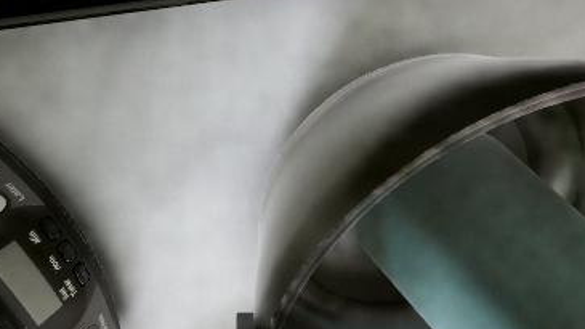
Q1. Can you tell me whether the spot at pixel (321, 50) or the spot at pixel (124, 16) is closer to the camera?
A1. the spot at pixel (124, 16)

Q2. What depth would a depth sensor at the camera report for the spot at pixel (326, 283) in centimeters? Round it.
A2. ~25 cm

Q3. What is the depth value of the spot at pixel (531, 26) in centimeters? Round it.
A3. ~22 cm

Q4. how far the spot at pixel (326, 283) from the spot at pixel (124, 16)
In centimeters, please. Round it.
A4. ~17 cm

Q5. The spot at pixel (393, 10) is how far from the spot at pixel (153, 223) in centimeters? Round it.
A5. ~16 cm

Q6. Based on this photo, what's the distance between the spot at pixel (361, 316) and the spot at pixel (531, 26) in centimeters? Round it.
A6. ~18 cm

